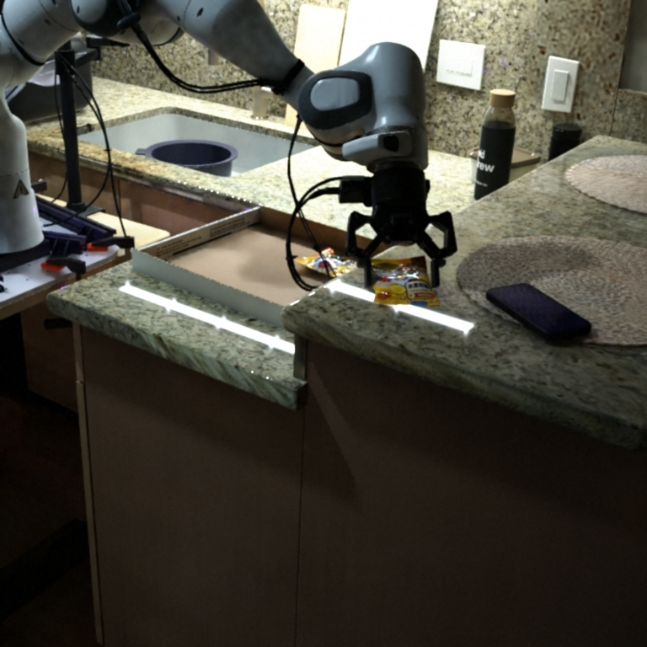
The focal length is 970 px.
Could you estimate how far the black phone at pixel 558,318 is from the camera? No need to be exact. ~1.2 m
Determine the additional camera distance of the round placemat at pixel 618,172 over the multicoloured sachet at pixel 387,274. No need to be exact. ~0.5 m
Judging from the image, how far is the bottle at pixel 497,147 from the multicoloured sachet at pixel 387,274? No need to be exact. ~0.8 m
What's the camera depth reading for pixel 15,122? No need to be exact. ~1.7 m
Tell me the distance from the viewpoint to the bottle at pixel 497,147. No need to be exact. ~2.0 m
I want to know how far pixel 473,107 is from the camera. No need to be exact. ~2.3 m
